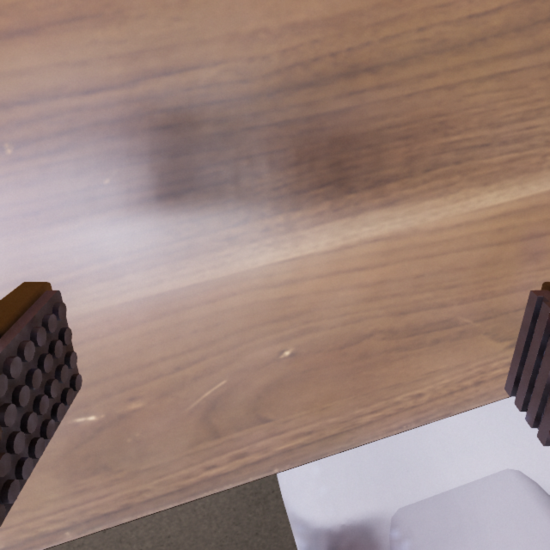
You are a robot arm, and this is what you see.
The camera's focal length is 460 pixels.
- the point at (234, 382) camera distance: 21.2 cm.
- nearer of the point at (220, 76) and the point at (312, 332): The point at (220, 76).
- the point at (461, 373) depth: 23.8 cm.
